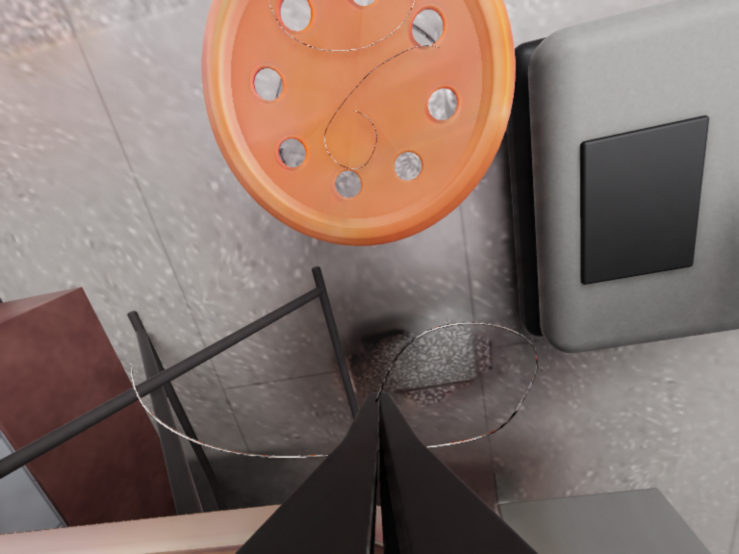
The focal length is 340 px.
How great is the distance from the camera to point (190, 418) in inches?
33.84

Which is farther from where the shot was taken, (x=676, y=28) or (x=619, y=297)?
(x=619, y=297)

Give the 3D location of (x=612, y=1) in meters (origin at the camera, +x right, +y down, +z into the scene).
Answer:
(0.385, -0.437, 0.538)

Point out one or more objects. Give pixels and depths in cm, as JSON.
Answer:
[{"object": "orange stool", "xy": [306, 192], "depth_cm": 33.8}]

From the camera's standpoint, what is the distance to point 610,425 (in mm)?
810

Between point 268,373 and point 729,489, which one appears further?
point 729,489

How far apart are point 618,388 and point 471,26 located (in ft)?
2.718

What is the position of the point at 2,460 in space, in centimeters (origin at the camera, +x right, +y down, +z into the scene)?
(-40.7, 20.3, 37.7)

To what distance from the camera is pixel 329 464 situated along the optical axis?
6.6 centimetres

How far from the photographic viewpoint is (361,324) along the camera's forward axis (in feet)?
2.457

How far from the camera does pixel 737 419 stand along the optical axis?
2.589 ft

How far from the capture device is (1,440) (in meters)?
0.569

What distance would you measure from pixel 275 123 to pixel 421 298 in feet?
1.603

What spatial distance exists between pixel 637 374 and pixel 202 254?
3.234 feet

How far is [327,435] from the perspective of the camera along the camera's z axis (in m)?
0.858

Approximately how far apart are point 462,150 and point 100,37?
0.681m

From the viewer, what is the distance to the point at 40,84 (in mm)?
616

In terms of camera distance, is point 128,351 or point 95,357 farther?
point 128,351
